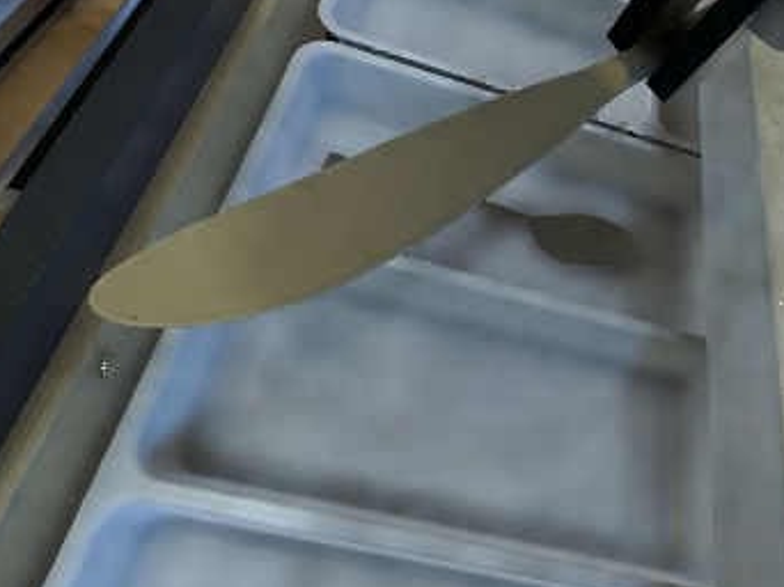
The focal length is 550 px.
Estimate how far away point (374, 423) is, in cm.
27.8
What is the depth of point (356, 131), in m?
0.35
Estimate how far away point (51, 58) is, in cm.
33.8
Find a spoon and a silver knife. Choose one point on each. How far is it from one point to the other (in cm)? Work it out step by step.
Spoon: pixel (608, 246), depth: about 35.1 cm
Silver knife: pixel (317, 248), depth: about 8.9 cm
Difference in the image plane: about 11.6 cm
Depth difference = 35.1 - 8.9 = 26.2 cm
Distance = sqrt(difference in the image plane^2 + depth difference^2) = sqrt(11.6^2 + 26.2^2) = 28.7 cm
